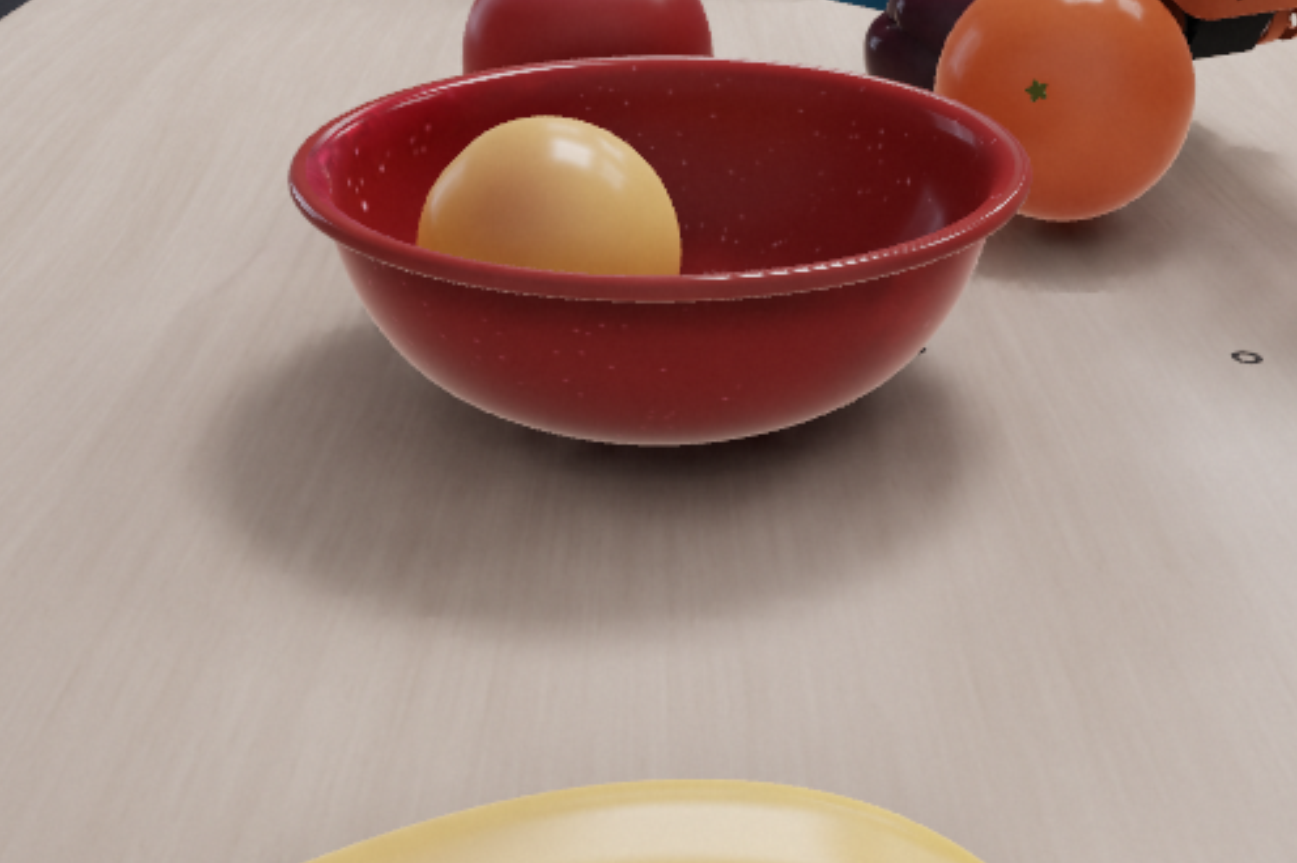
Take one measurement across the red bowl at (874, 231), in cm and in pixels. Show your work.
Actual span ≈ 12.5 cm
Edge pixels: (337, 249), (980, 249)
Apparent span = 980 − 337 = 643 px
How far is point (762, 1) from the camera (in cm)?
76.2
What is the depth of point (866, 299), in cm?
32.2
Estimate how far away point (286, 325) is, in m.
0.422
